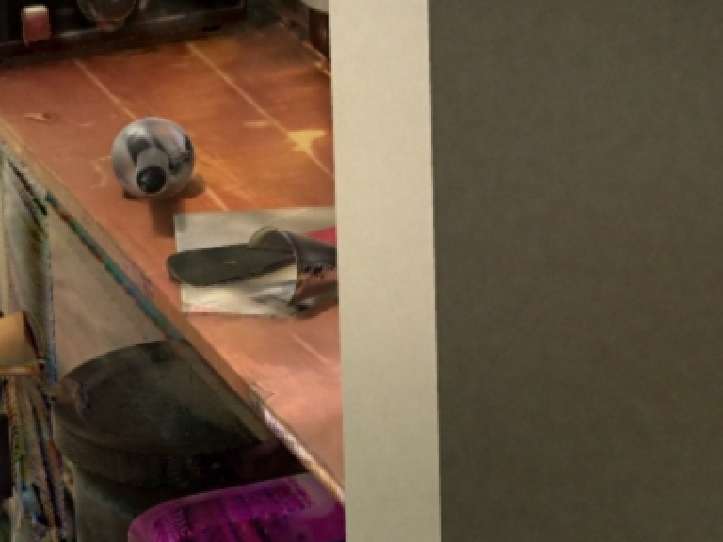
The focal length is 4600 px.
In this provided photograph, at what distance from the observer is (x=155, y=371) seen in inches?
158.11

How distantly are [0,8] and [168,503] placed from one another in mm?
463

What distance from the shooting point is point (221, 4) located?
3971mm

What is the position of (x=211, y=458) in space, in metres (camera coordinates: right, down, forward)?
(-0.125, 0.156, 3.843)

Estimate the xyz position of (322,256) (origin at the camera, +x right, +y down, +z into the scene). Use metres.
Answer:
(-0.029, -0.011, 3.445)

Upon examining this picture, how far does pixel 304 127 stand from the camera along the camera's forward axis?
149.35 inches

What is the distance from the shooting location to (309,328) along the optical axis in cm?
342.1

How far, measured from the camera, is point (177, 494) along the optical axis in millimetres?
3870

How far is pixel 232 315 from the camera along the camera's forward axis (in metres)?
3.44

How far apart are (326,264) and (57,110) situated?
476mm

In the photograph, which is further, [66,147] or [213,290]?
[66,147]

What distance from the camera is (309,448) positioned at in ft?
10.60

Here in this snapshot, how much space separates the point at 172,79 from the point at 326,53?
0.448ft

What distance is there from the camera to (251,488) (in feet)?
12.36

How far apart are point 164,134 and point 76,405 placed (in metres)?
0.39

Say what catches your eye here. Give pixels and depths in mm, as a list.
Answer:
- spatula (238, 256): 3525 mm

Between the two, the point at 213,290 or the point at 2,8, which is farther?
the point at 2,8
